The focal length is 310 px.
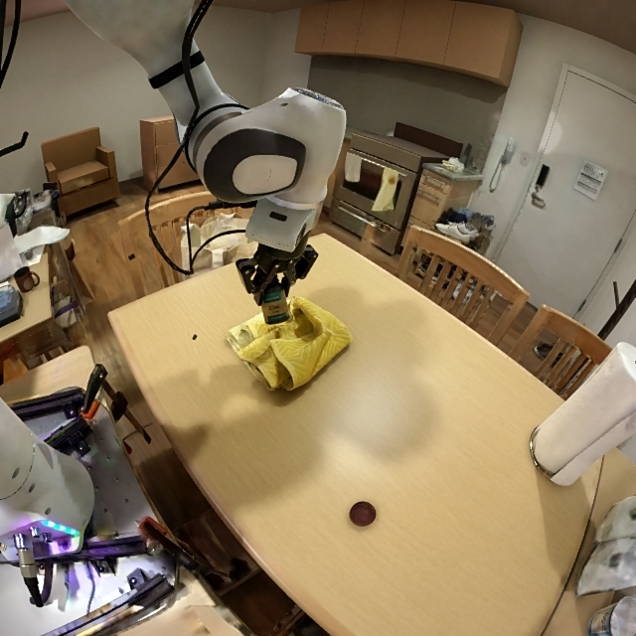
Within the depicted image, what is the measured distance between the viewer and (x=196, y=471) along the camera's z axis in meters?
0.432

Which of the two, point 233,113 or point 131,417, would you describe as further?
point 131,417

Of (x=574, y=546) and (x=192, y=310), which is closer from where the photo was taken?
(x=574, y=546)

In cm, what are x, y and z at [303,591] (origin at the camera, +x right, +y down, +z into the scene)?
(-2.0, 38.1, 31.8)

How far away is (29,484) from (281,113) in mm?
489

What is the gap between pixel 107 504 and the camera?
34.2 cm

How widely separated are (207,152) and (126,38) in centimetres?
14.1

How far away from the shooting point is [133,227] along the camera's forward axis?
0.841m

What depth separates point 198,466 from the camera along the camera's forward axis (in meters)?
0.439

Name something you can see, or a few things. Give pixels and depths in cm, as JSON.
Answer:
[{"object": "dark red bottle cap", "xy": [359, 515], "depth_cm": 41.6}, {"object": "chair", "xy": [517, 295], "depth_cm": 81.6}, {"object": "white paper towel roll", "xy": [569, 444], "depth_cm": 42.2}, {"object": "yellow cloth", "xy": [305, 341], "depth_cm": 63.0}]

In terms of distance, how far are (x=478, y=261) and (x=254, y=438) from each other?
0.846m

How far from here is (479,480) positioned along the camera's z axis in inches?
18.58

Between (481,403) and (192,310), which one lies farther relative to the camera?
(192,310)

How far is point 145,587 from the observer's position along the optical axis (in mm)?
249

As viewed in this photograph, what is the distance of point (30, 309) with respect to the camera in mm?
645

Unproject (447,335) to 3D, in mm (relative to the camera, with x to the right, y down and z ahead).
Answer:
(336, 45, 764)

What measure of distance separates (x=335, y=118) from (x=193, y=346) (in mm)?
516

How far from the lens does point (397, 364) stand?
26.30 inches
